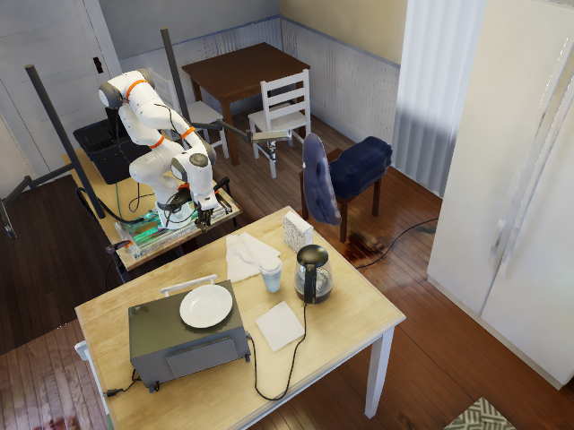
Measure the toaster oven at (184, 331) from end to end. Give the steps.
Actual size ≈ 35.5 cm
Edges: (129, 349), (240, 314)
Size in pixels = √((240 − 129)² + (349 − 314)²) = 116 px
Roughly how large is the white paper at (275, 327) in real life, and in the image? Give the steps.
Actual size ≈ 13.9 cm
Edges: (263, 335), (295, 316)
Size in pixels = √((295 − 263)² + (335 − 316)²) = 37 px
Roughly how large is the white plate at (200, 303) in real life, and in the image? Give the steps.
Actual size ≈ 17.0 cm
Edges: (180, 306), (231, 306)
Size in pixels = 231 − 180 = 51 px
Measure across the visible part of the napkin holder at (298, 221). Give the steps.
Actual size ≈ 15.3 cm
Edges: (291, 211), (312, 239)
Size in pixels = √((312 − 291)² + (239 − 211)²) = 35 px
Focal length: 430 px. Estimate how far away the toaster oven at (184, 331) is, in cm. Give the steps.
Depth = focal length × actual size ÷ size in pixels = 430 × 35.5 ÷ 116 = 131.6 cm
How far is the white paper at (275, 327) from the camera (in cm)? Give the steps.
Depth = focal length × actual size ÷ size in pixels = 430 × 13.9 ÷ 37 = 161.5 cm
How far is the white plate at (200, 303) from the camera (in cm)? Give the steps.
Depth = focal length × actual size ÷ size in pixels = 430 × 17.0 ÷ 51 = 143.3 cm
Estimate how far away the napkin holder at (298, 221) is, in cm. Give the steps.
Depth = focal length × actual size ÷ size in pixels = 430 × 15.3 ÷ 35 = 188.0 cm
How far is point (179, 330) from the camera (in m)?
1.358
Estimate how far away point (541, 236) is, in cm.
190.7
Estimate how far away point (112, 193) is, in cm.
234.3
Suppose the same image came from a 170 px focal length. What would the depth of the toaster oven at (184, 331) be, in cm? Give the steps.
Depth = focal length × actual size ÷ size in pixels = 170 × 35.5 ÷ 116 = 52.0 cm
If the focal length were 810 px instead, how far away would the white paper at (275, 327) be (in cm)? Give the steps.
Depth = focal length × actual size ÷ size in pixels = 810 × 13.9 ÷ 37 = 304.3 cm
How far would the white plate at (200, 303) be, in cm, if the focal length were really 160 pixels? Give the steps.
Depth = focal length × actual size ÷ size in pixels = 160 × 17.0 ÷ 51 = 53.3 cm
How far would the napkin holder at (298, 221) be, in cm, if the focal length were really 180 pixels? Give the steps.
Depth = focal length × actual size ÷ size in pixels = 180 × 15.3 ÷ 35 = 78.7 cm
